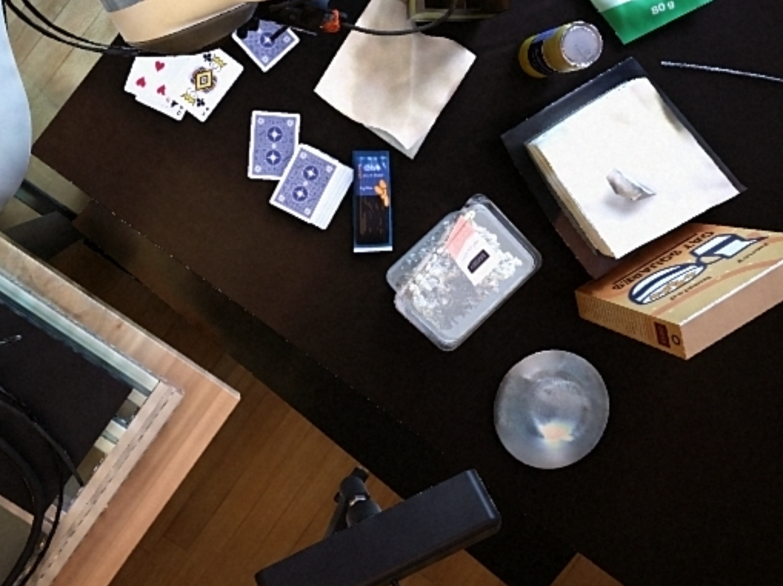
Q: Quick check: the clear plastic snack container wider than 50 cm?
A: nope
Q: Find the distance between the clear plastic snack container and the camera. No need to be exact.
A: 115 cm
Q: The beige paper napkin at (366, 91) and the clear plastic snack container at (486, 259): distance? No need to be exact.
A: 27 cm
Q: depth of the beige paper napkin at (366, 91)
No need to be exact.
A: 119 cm
